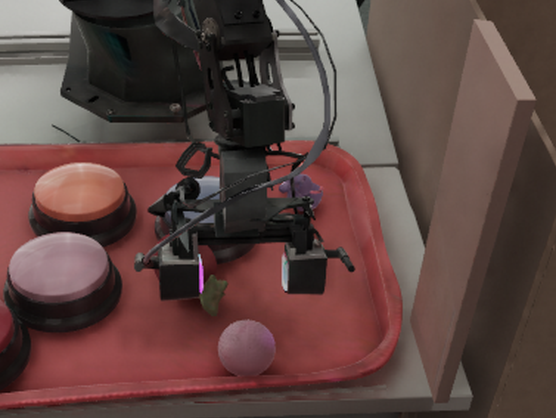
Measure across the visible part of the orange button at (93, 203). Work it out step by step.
Actual size ≈ 8.5 cm
Opposite edges: (32, 195), (136, 210)
Size in pixels = √((136 − 32)² + (210 − 195)²) = 105 px
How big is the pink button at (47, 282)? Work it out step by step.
Actual size ≈ 8.7 cm
Opposite edges: (4, 282), (122, 282)
Size in pixels = 122 − 4 = 118 px
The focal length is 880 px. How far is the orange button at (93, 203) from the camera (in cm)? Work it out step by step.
Depth = focal length × actual size / size in pixels = 880 × 8.5 / 105 = 71.2 cm
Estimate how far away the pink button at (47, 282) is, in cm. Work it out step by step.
Depth = focal length × actual size / size in pixels = 880 × 8.7 / 118 = 64.9 cm
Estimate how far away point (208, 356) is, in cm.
66.5
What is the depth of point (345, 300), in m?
0.719
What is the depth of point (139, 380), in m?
0.644
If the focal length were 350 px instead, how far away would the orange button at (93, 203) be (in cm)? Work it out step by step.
Depth = focal length × actual size / size in pixels = 350 × 8.5 / 105 = 28.3 cm
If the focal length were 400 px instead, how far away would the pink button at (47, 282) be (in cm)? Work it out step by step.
Depth = focal length × actual size / size in pixels = 400 × 8.7 / 118 = 29.5 cm
